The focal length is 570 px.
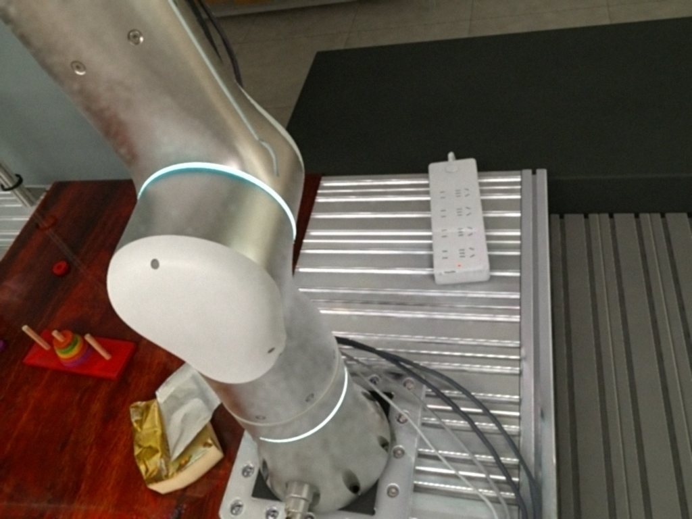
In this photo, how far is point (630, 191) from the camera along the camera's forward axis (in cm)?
100.7

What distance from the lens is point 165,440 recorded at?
2.404 ft

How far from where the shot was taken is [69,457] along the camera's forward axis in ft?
2.60

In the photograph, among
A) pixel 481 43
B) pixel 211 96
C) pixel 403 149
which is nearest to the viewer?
pixel 211 96

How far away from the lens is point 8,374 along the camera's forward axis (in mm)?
913

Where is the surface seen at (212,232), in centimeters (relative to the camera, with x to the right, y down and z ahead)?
(-8.7, -1.8, 37.2)

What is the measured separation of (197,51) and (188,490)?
563mm

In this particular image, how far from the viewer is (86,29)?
321mm

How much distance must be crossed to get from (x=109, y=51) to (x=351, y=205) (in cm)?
68.0

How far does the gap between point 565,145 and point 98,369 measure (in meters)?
0.89

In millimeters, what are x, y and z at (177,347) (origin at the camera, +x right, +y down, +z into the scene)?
(-124, 64, 423)

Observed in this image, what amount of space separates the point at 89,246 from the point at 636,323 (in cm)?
94.5

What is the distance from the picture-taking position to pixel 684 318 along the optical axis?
2.795 ft

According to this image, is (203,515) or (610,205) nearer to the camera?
(203,515)

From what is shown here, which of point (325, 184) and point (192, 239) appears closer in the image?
point (192, 239)

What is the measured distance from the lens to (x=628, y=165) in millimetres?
998

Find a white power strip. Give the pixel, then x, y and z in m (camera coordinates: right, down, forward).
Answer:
(449, 199), at (0.164, -0.096, 0.914)

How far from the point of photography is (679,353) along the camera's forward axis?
0.81 m
